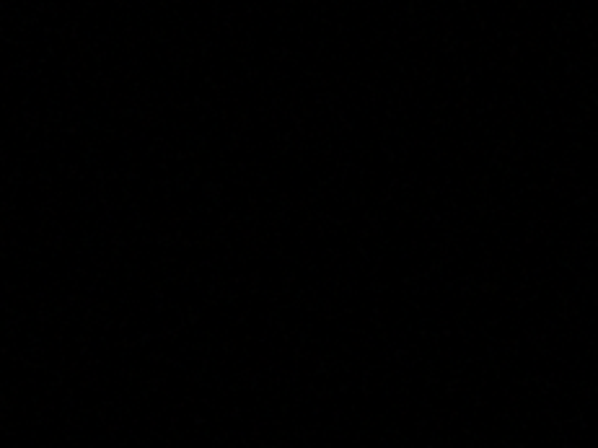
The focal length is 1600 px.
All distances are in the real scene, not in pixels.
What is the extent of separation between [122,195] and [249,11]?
203 millimetres

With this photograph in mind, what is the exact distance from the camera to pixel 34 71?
1.309m

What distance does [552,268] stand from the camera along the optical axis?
3.964ft

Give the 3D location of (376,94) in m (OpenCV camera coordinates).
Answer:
(0.058, -0.097, 1.208)

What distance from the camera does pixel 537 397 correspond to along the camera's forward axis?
125.3 cm

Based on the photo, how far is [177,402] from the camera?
138.1cm

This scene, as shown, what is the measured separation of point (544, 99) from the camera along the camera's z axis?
1.162 meters

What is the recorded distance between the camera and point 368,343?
50.79 inches

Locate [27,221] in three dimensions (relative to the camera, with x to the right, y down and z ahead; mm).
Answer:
(-233, -2, 1368)

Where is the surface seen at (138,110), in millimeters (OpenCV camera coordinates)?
(-129, -92, 1287)

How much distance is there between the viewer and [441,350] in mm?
1269

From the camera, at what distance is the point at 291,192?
1.265 m

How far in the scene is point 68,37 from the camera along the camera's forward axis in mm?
1286
